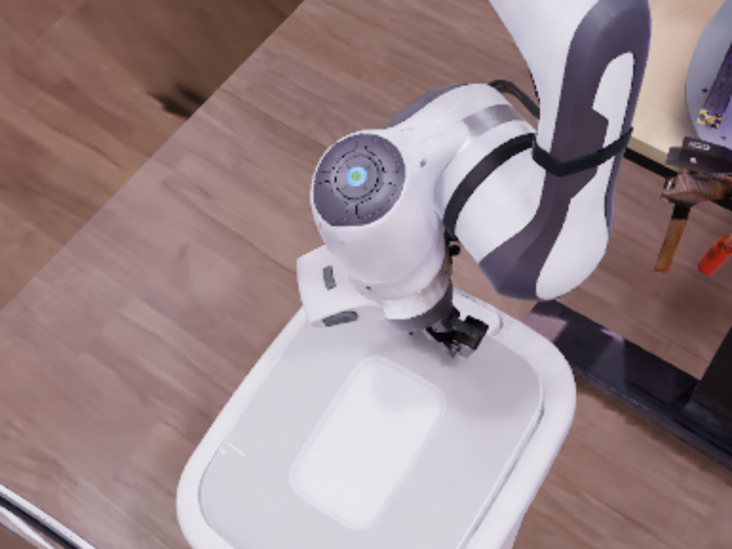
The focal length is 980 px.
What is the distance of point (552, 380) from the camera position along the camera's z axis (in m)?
1.008

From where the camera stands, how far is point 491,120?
2.358ft

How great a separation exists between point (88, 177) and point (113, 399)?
0.486 m

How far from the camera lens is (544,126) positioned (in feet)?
2.012

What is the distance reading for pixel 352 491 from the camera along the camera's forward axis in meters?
0.961

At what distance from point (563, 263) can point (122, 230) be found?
4.324 ft

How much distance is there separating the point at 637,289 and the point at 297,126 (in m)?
0.723

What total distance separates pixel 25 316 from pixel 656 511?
114.2 cm

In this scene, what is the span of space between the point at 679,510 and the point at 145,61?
53.57 inches

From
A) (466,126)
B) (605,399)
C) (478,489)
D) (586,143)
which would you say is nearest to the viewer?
(586,143)

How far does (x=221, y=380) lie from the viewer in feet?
5.518

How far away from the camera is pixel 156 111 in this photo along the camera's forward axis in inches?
78.60

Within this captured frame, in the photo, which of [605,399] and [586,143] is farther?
[605,399]

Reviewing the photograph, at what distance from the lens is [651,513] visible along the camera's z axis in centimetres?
150.0

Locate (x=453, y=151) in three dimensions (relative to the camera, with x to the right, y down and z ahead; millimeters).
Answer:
(62, -88, 711)

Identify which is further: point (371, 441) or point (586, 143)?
point (371, 441)

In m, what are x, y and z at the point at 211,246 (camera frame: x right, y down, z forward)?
(-0.285, -0.052, 1.822)

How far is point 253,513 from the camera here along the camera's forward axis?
96.6 cm

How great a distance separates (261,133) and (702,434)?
100.2 centimetres

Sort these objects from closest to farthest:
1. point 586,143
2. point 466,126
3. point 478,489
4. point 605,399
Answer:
point 586,143 → point 466,126 → point 478,489 → point 605,399

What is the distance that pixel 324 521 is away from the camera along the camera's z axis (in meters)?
0.950

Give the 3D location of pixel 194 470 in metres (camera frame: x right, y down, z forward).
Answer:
(-0.176, 0.201, 0.997)

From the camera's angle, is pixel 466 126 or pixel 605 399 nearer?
pixel 466 126
